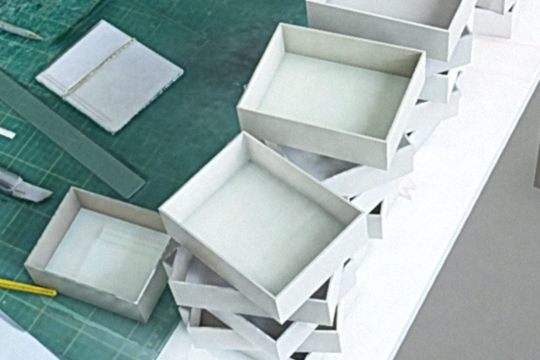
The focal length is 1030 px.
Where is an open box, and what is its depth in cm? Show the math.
Position in the image: (111, 255)
Edge pixels: (85, 301), (121, 201)
Size in the image = √((121 - 85)² + (301 - 201)²) = 106 px
Actual size ≈ 11.1 cm
Distance = focal length · actual size / size in the image = 1030 · 11.1 / 106 = 107.9 cm
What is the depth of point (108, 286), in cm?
105.6
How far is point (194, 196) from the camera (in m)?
0.880
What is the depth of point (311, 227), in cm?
85.4
